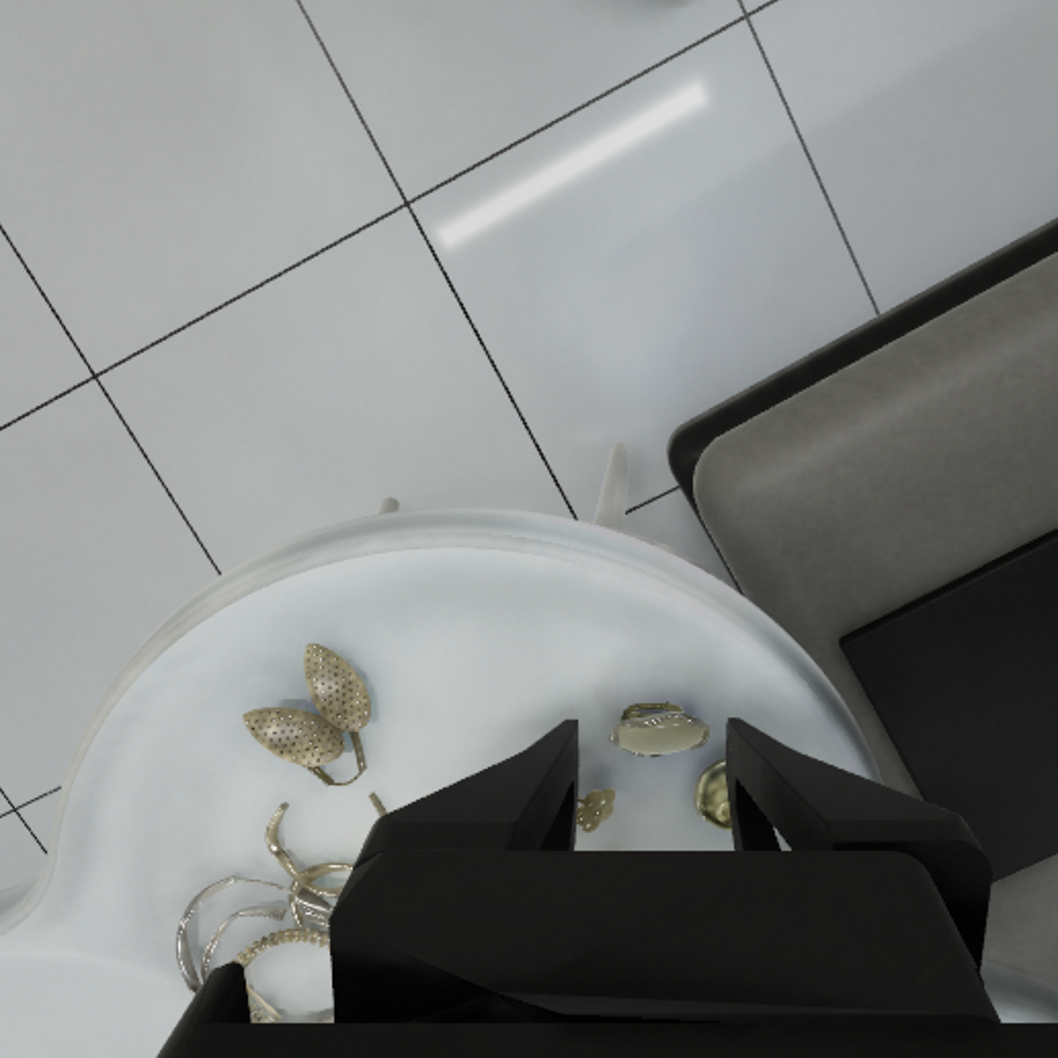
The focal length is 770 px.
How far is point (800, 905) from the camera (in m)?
0.09
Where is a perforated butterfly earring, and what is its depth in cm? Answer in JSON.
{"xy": [341, 689], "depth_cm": 18.0}
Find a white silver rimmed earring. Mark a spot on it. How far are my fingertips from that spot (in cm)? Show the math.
Where the fingertips would meet: pixel (652, 744), depth ≈ 17.4 cm
White silver rimmed earring: pixel (669, 735), depth ≈ 17.7 cm
Forward = object depth - fingertip depth = 17.7 - 17.4 = 0.3 cm
Right of the fingertips ≈ 0.4 cm
Down from the fingertips ≈ -0.1 cm
Straight-line distance = √(forward² + right² + down²) = √(0.3² + 0.4² + (-0.1)²) = 0.5 cm
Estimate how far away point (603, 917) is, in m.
0.09
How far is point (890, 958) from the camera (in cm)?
7.9
